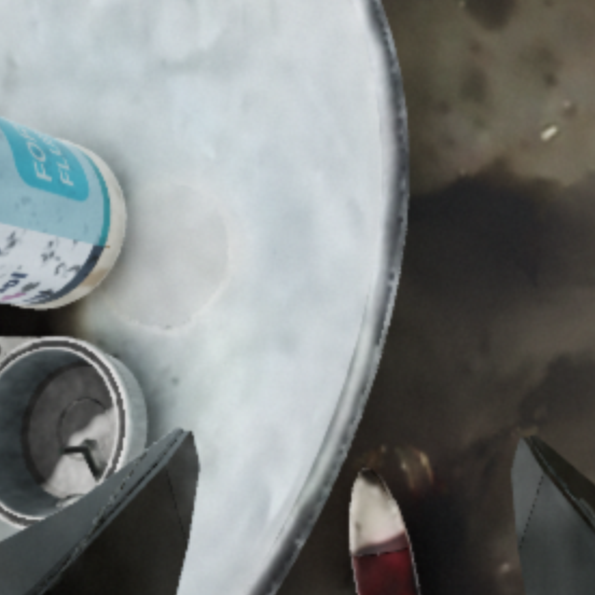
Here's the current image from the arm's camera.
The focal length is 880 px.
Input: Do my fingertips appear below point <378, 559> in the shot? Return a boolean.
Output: False
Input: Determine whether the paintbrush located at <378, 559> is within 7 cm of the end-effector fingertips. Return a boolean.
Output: False
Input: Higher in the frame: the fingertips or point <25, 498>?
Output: The fingertips
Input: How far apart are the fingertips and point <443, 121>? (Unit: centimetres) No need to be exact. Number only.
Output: 16
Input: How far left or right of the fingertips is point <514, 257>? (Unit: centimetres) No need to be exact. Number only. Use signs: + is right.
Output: 4
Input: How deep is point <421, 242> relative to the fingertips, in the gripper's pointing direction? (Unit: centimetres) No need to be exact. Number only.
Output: 12
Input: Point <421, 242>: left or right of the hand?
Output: right
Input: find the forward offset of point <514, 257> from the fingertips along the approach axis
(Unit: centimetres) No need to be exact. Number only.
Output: 11
